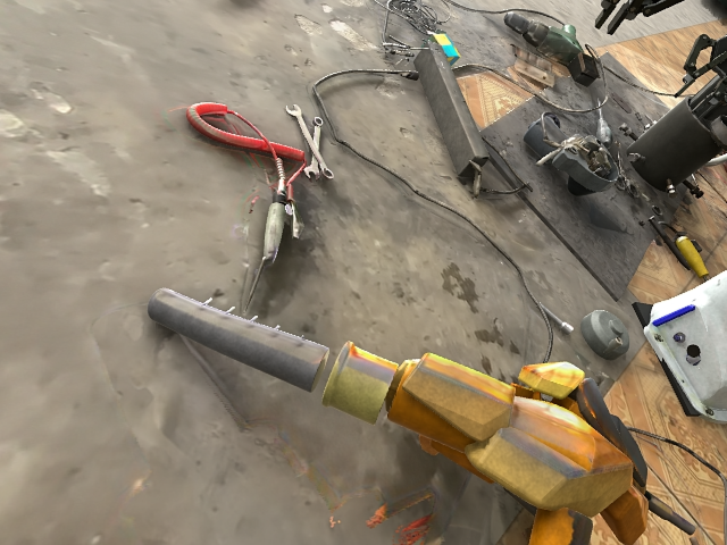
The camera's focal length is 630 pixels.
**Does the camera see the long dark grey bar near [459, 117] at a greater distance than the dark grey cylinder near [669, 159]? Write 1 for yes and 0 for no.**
0

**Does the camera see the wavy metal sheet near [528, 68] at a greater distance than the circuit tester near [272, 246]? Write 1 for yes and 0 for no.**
1

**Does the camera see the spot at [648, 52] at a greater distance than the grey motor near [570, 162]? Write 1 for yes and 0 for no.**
1

